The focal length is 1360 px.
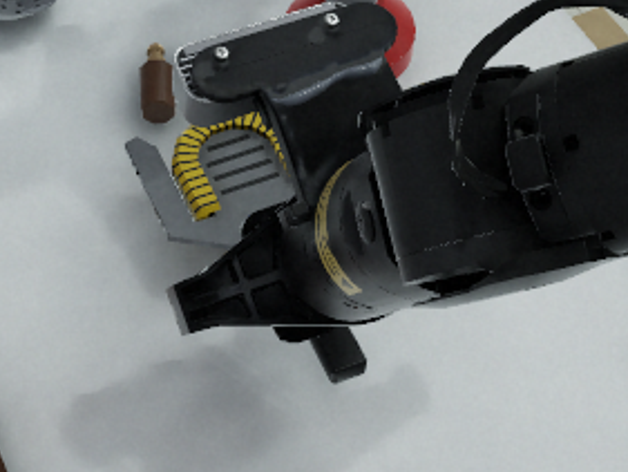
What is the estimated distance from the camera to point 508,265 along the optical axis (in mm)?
373

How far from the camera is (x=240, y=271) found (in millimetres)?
523

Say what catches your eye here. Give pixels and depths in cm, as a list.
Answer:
- hawthorne strainer (224, 162): 65.4 cm

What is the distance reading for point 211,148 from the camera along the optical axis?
2.160 ft

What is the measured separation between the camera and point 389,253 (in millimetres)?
417

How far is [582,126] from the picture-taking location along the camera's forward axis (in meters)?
0.362

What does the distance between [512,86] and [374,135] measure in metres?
0.042

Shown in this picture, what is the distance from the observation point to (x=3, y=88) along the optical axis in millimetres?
727

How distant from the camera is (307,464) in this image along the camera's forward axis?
0.601 metres

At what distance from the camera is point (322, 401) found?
62.0 centimetres

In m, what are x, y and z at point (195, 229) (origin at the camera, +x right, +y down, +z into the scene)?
(-0.055, -0.003, 0.630)

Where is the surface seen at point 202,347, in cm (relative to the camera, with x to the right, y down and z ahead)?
(-5.2, 5.2, 63.5)
